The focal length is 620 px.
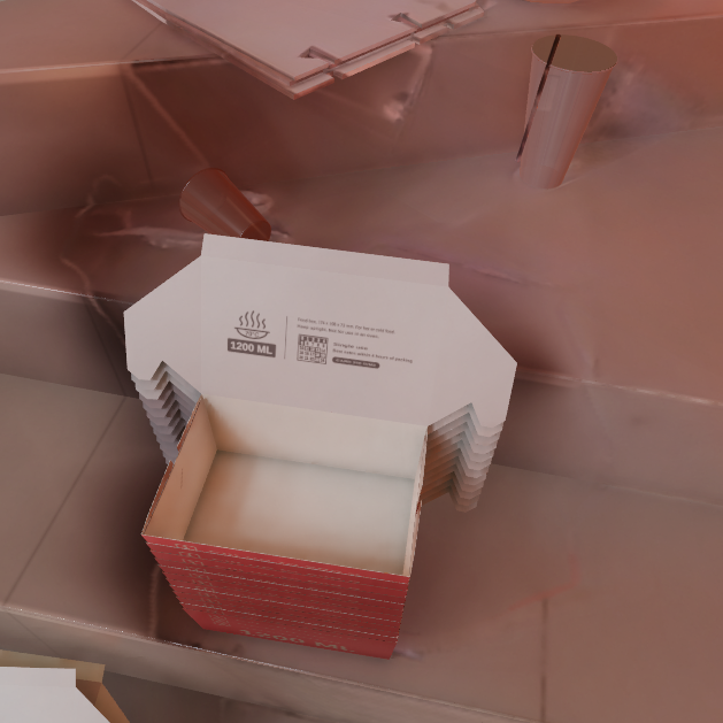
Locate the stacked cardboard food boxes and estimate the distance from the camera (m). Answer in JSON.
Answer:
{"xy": [229, 571], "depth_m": 0.432}

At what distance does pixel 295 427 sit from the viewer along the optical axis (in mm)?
492

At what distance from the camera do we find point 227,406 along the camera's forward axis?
48.9 cm

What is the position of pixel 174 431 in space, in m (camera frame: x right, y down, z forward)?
(-0.161, 0.061, 0.541)

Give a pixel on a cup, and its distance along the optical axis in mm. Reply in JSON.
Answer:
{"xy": [562, 94], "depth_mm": 655}

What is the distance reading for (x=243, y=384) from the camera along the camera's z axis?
47.5 cm

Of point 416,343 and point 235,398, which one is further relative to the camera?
point 235,398

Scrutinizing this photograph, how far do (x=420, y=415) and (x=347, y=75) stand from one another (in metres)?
0.350

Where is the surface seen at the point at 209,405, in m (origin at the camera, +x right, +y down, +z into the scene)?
(-0.119, 0.035, 0.491)

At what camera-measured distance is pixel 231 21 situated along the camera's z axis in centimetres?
65.0

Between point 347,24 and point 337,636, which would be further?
point 347,24

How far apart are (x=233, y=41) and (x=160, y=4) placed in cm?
12.4

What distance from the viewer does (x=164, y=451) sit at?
0.561 metres

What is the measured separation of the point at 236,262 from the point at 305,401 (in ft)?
0.376

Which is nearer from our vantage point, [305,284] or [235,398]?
[305,284]

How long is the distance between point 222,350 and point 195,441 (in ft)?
0.247

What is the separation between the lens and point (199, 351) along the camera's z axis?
47.0 centimetres

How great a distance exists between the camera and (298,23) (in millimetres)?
652

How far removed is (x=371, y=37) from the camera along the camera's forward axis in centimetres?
63.5
